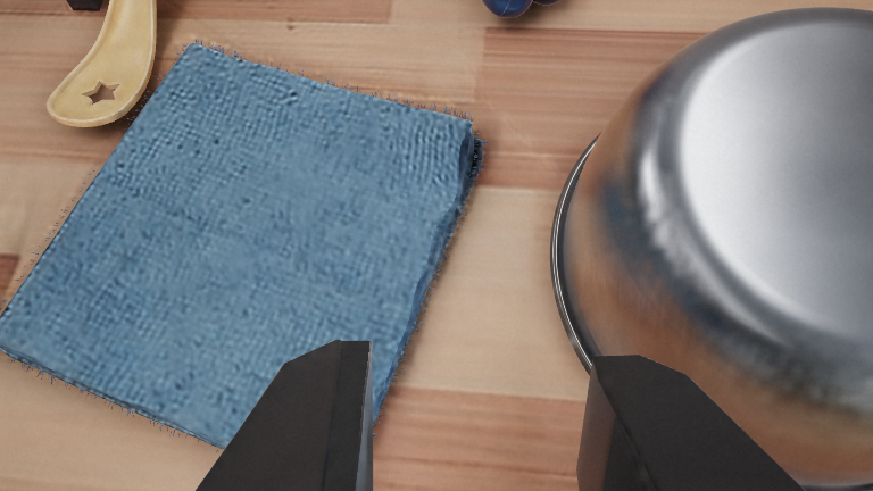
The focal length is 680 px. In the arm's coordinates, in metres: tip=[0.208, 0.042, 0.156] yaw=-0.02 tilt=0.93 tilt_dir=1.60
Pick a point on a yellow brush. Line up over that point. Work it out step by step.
Yellow brush: pixel (125, 23)
Going straight down, the gripper lands at: (484, 483)
Error right in the image ≈ -0.115 m
Error up in the image ≈ 0.147 m
Image right, in the arm's axes = (cos(yaw), sin(yaw)) = (cos(-0.02), sin(-0.02)) = (1.000, -0.020)
Image up, in the arm's axes = (-sin(yaw), cos(yaw)) = (0.020, 1.000)
Move = error right × image right + error up × image up = -0.115 × (1.000, -0.020) + 0.147 × (0.020, 1.000) = (-0.112, 0.149) m
New position = tip + move = (0.208, 0.042) + (-0.112, 0.149) = (0.096, 0.191) m
Length of the move = √((-0.112)² + 0.149²) = 0.186 m
Lined up to begin with (within 0.02 m)? 0.186 ≥ 0.02, so no
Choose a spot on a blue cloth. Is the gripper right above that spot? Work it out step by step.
Blue cloth: pixel (166, 239)
Going straight down, the gripper lands at: (484, 483)
Error right in the image ≈ -0.085 m
Error up in the image ≈ 0.064 m
Image right, in the arm's axes = (cos(yaw), sin(yaw)) = (cos(-0.02), sin(-0.02)) = (1.000, -0.020)
Image up, in the arm's axes = (-sin(yaw), cos(yaw)) = (0.020, 1.000)
Move = error right × image right + error up × image up = -0.085 × (1.000, -0.020) + 0.064 × (0.020, 1.000) = (-0.084, 0.066) m
New position = tip + move = (0.208, 0.042) + (-0.084, 0.066) = (0.124, 0.108) m
Length of the move = √((-0.084)² + 0.066²) = 0.107 m
Lined up (within 0.02 m)? 0.107 ≥ 0.02, so no
